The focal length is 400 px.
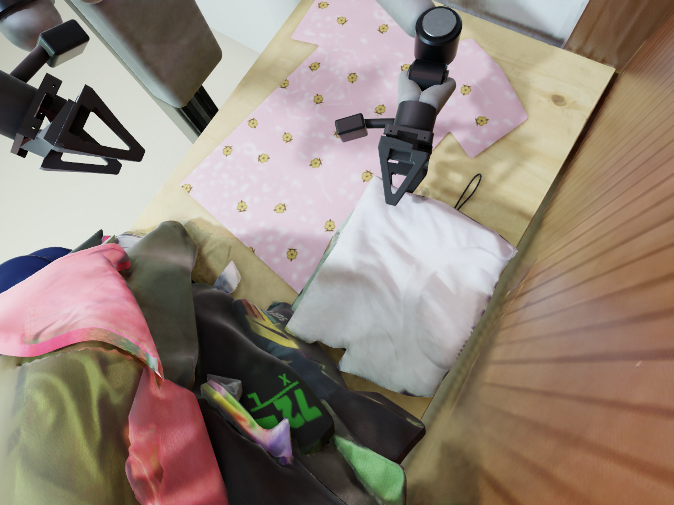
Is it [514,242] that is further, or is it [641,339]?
[514,242]

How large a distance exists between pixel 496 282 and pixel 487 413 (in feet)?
0.731

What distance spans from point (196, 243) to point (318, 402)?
1.458 ft

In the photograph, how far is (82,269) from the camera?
0.460 m

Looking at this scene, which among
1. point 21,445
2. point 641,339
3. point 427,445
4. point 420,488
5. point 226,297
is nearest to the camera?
point 641,339

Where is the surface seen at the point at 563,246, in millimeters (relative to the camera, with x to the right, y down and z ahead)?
(251, -6, 442)

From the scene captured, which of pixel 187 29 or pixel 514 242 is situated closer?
pixel 514 242

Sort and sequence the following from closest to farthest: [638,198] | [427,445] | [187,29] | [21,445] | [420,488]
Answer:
[21,445]
[638,198]
[420,488]
[427,445]
[187,29]

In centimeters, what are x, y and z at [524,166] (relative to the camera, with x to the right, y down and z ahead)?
(33.2, -15.3, 70.7)

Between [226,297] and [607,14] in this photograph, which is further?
[607,14]

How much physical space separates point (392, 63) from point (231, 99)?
33.4cm

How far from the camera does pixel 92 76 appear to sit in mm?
1885

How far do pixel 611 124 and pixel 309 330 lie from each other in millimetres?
514

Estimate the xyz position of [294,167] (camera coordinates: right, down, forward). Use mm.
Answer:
(-82, -162, 760)

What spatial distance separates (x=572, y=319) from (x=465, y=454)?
0.529ft

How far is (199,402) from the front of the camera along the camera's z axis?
1.147 feet

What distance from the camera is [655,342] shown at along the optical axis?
7.46 inches

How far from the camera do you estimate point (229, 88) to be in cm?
176.3

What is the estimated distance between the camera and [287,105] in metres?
0.800

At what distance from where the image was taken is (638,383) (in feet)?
0.607

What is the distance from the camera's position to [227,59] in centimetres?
180.8

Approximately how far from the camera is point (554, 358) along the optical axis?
0.965 feet

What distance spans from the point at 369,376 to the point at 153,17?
0.702 metres
